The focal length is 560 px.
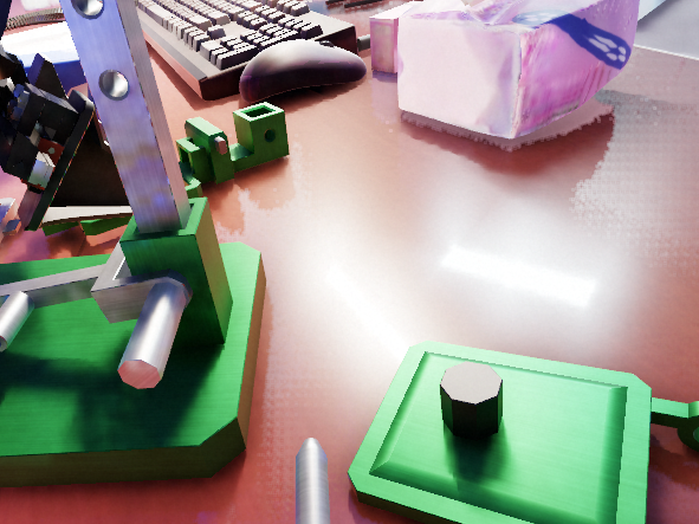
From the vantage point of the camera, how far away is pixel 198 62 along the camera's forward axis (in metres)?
0.49

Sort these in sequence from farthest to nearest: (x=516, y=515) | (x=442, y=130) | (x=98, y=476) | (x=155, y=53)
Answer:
1. (x=155, y=53)
2. (x=442, y=130)
3. (x=98, y=476)
4. (x=516, y=515)

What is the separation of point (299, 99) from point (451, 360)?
12.25 inches

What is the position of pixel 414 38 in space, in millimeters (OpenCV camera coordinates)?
(39, -140, 369)

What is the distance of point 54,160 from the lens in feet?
0.72

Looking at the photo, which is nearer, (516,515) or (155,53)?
(516,515)

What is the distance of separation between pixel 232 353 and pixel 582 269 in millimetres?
149

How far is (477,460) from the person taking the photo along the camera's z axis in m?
0.15

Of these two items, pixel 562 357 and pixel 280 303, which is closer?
pixel 562 357

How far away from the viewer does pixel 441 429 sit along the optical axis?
0.17m

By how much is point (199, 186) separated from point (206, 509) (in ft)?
0.64

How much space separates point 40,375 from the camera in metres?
0.18

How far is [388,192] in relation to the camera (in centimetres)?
31.0

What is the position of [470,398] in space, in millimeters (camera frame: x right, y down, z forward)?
(32, 37, 154)

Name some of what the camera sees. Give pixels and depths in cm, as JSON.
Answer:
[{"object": "pink tissue box", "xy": [536, 27], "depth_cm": 32.0}, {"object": "green lid", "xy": [556, 497], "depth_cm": 14.2}, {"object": "black mouse", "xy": [318, 69], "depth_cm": 43.5}]

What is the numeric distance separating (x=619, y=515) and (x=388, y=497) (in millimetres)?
56

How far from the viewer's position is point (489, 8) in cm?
35.1

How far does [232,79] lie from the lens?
46.0 centimetres
